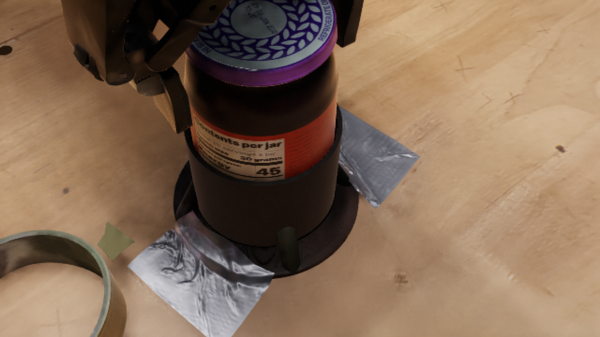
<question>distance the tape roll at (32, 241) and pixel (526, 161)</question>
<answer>11.2 inches</answer>
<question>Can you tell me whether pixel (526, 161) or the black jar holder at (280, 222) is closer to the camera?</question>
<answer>The black jar holder at (280, 222)</answer>
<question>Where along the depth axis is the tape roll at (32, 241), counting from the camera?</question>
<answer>13.9 inches</answer>
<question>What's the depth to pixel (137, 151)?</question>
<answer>16.4 inches</answer>
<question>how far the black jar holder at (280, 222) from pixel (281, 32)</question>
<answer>4.2 inches</answer>
